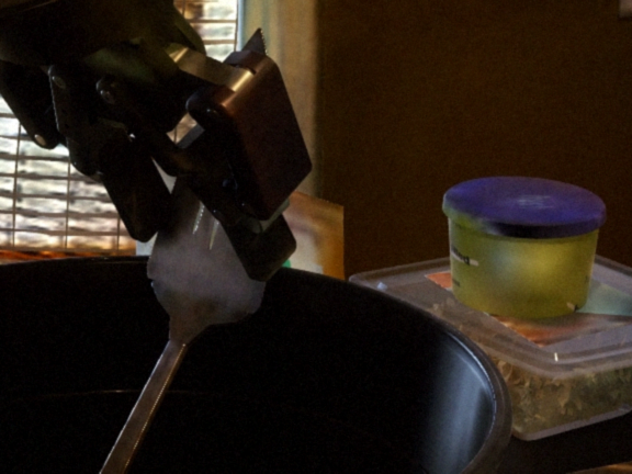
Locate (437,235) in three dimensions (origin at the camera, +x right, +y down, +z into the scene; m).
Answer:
(0.115, -0.002, 2.325)

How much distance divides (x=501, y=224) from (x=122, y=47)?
2.163ft

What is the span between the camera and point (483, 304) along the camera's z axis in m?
1.49

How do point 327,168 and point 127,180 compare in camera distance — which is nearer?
point 127,180

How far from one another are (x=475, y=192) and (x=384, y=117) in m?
0.76

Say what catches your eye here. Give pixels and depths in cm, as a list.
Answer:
- clear plastic food container [560,403]: 145.1 cm
- green tub [491,288]: 147.8 cm

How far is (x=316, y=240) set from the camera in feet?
4.30

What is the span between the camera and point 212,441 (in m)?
0.99

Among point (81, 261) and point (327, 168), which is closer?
point (81, 261)

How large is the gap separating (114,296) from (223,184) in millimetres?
141

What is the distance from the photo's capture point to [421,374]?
930 mm

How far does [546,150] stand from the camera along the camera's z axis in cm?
233.3

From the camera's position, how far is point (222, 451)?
0.99m

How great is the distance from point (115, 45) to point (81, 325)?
19.0 cm

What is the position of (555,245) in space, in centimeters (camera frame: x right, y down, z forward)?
(14.2, 0.5, 146.1)

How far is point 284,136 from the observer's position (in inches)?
32.79

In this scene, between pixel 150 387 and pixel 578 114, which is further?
pixel 578 114

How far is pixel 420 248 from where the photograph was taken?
2324 millimetres
